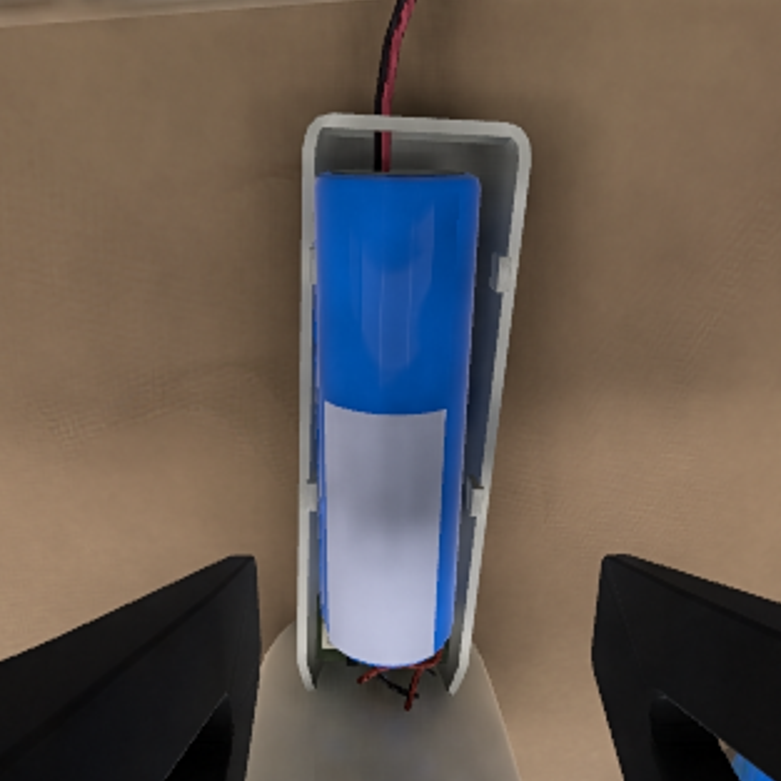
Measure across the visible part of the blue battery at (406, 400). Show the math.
Actual size ≈ 2.2 cm
Opposite edges: (315, 400), (465, 400)
Size in pixels = 465 - 315 = 150 px
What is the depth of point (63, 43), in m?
0.092
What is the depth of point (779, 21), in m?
0.091
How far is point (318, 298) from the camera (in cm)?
8.9
